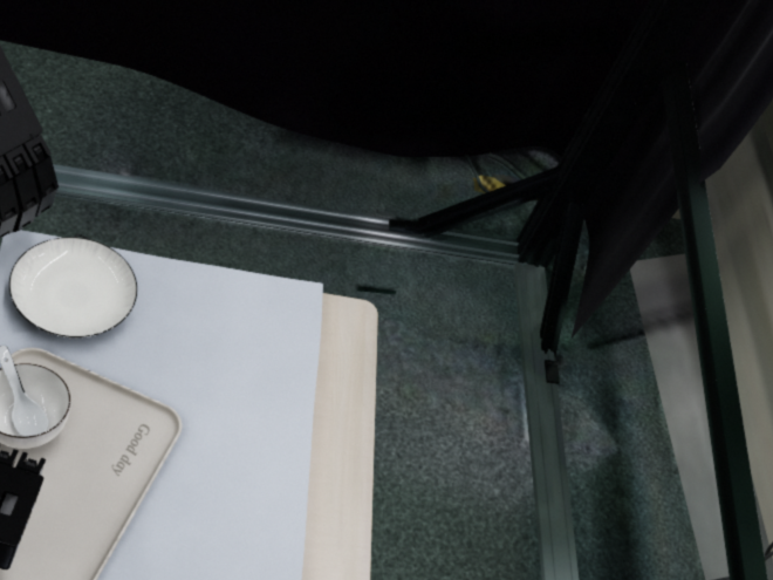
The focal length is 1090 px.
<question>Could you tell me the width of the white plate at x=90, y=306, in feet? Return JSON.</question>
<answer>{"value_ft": 0.6}</answer>
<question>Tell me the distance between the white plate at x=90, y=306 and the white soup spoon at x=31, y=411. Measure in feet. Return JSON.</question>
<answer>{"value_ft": 0.7}</answer>
